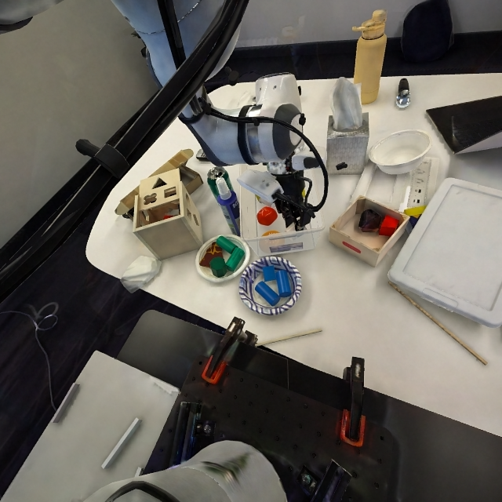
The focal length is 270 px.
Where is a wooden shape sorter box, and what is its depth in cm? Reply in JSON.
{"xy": [165, 239], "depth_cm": 73.4}
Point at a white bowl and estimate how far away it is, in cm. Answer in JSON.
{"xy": [385, 153], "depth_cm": 81.4}
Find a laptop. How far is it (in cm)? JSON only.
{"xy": [474, 118], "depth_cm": 83.7}
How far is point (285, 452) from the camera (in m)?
0.365
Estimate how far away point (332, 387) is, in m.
0.407
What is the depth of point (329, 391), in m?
0.405
